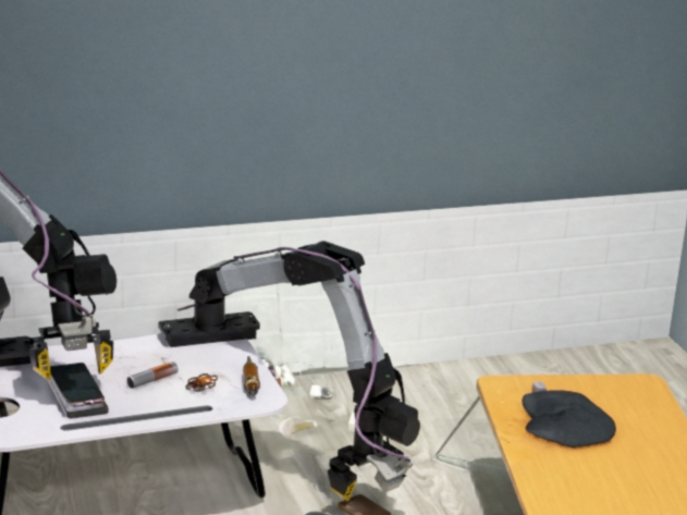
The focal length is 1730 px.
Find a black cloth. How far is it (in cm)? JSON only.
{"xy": [571, 417], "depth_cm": 330.0}
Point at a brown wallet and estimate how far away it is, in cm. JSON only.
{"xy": [376, 512], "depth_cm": 342.7}
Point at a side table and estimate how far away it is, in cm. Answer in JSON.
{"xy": [638, 489], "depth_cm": 313.3}
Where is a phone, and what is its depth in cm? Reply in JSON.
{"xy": [75, 376], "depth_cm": 327.8}
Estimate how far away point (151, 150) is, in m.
3.563
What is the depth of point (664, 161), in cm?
400.9
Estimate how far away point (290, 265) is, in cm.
326.1
